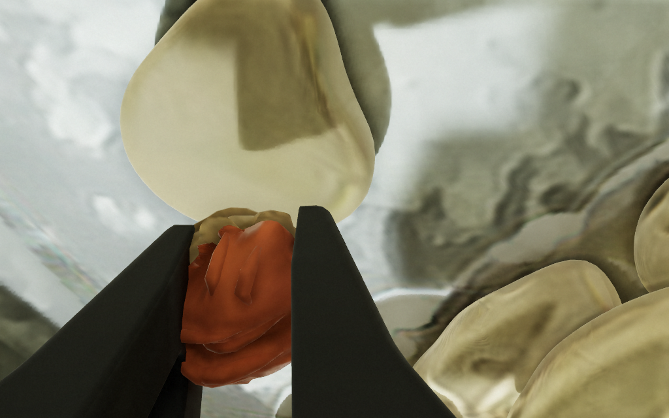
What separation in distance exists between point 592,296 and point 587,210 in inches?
0.59

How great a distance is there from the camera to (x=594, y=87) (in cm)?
11.6

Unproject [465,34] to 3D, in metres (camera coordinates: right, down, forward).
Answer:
(0.019, -0.025, 0.111)

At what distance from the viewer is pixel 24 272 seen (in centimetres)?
14.1

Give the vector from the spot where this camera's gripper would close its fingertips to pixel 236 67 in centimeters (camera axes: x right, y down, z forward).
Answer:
(-0.3, -2.4, 0.5)

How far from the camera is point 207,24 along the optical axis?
94 millimetres

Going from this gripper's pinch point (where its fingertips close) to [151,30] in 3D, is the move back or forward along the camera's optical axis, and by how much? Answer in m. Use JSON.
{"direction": "forward", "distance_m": 0.018}

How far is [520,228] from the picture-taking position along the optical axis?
0.441 ft

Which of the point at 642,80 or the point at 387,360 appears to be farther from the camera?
the point at 642,80

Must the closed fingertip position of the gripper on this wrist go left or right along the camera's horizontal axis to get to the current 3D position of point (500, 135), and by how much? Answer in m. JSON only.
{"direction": "right", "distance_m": 0.036}

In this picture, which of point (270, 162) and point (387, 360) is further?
point (270, 162)

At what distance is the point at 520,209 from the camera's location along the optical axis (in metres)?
0.132

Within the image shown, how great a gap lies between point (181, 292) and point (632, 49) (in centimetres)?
7.5

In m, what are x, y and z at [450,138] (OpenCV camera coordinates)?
(0.019, -0.011, 0.122)

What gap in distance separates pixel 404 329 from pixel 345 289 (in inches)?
3.55

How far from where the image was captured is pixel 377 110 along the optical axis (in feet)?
0.390

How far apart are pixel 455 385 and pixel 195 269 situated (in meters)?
0.071

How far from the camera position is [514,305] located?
0.129 meters

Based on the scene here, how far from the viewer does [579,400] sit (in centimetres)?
11.6

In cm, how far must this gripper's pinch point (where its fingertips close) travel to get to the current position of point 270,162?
2.0

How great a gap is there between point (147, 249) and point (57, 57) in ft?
0.156

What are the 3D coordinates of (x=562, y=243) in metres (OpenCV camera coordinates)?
(0.041, 0.006, 0.137)

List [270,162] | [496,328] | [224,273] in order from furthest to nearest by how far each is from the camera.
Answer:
1. [496,328]
2. [270,162]
3. [224,273]

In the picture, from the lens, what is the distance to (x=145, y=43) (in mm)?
112

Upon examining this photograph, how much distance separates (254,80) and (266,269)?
1.15 inches

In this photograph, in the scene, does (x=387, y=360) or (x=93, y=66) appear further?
(x=93, y=66)

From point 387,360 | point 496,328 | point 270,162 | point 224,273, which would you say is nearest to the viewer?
point 387,360
